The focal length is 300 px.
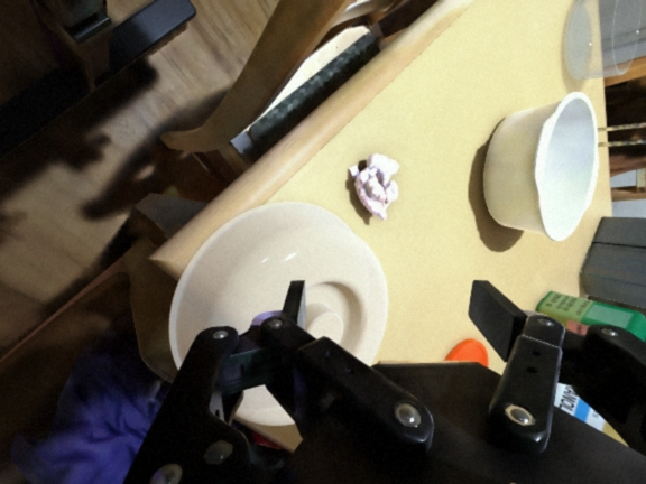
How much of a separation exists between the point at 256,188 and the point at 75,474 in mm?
428

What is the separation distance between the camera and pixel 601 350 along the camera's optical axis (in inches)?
4.05

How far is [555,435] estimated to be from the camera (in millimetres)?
68

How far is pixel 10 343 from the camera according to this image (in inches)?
30.96

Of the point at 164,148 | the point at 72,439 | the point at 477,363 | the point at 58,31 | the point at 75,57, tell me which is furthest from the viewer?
the point at 164,148

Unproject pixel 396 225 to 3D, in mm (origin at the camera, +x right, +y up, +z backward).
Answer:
(90, 20, -362)

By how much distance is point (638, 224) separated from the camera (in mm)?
741

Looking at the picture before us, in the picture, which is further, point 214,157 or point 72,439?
point 214,157

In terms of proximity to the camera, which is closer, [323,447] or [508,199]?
[323,447]

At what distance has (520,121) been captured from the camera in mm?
413

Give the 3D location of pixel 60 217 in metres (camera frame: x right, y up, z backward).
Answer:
(-0.661, 0.063, -0.799)

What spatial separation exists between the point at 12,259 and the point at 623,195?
1.71m

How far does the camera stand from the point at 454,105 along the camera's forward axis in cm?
38.8

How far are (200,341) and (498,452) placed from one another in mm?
88

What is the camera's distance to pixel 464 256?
0.46 m

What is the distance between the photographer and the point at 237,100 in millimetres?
402

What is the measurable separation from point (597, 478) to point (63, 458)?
0.55 metres
